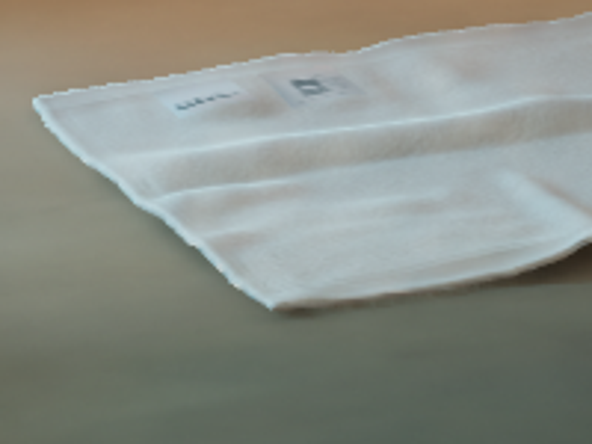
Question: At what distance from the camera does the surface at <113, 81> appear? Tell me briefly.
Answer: Roughly 2.71 m from the viewpoint.

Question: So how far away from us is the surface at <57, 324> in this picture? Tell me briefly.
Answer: 2.41 m from the camera.

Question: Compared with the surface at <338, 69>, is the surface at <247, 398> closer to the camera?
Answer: Yes

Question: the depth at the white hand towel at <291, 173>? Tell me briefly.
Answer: Roughly 2.57 m.

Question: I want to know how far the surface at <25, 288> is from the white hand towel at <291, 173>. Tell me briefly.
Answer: My estimate is 0.17 m.

